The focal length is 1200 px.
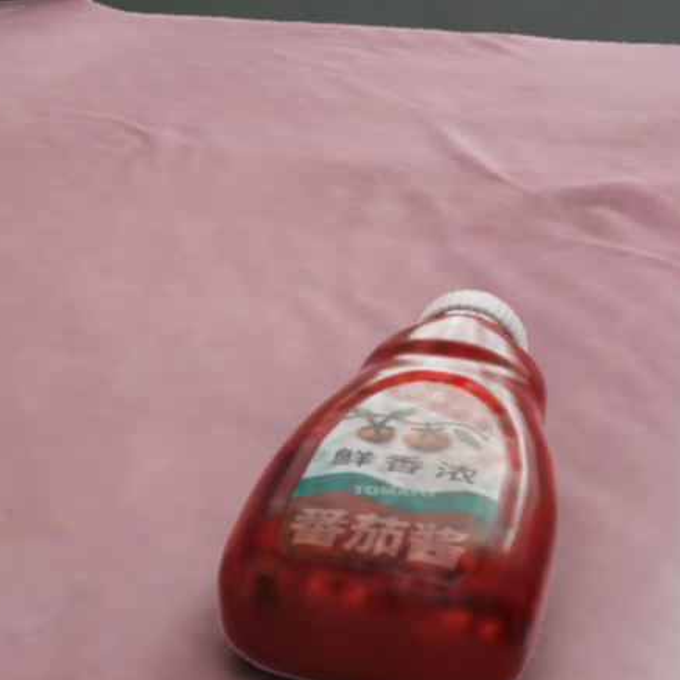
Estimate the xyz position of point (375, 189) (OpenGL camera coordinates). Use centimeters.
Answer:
(1.8, 7.7, -60.7)

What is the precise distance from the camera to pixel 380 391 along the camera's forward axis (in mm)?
344

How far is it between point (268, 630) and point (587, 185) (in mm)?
370

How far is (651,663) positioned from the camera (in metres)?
0.297

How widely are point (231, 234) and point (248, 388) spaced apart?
14.8 centimetres

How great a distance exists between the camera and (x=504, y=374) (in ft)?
1.170

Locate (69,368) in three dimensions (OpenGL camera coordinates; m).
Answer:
(-0.099, -0.010, -0.444)

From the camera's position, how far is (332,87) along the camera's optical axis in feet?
2.570

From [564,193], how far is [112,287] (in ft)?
0.749

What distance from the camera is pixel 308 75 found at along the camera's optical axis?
0.814m

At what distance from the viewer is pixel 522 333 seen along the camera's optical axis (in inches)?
15.75

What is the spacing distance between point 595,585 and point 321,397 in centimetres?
13.3

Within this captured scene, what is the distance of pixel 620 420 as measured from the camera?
39.8cm

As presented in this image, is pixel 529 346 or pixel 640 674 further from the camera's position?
pixel 529 346

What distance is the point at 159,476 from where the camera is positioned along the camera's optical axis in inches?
15.00

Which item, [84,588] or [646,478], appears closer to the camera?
[84,588]

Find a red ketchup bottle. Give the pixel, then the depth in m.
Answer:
[360,560], 0.278 m

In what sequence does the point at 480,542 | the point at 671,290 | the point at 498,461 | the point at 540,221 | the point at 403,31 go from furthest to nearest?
the point at 403,31 → the point at 540,221 → the point at 671,290 → the point at 498,461 → the point at 480,542
